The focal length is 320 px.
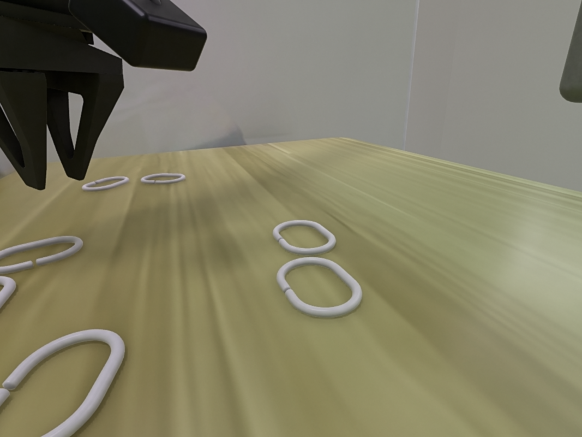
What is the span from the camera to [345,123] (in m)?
0.744

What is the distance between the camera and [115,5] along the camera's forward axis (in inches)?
5.02

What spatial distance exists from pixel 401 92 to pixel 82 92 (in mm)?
744

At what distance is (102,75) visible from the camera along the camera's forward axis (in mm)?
193

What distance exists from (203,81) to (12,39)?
0.485 m

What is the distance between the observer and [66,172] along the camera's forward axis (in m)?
0.231

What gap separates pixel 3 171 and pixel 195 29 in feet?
1.547

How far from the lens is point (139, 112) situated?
1.957 feet

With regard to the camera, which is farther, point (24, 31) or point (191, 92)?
point (191, 92)

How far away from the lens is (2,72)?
0.496 feet

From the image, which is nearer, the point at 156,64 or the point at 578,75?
the point at 156,64

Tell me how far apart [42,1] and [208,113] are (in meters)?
0.471

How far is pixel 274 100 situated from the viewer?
0.648 m

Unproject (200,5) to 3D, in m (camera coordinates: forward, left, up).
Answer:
(0.563, 0.160, 0.377)

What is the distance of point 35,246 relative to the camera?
23.0cm

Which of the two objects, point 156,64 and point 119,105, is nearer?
point 156,64

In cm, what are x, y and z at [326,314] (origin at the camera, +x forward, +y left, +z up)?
(14.8, -1.7, -4.5)
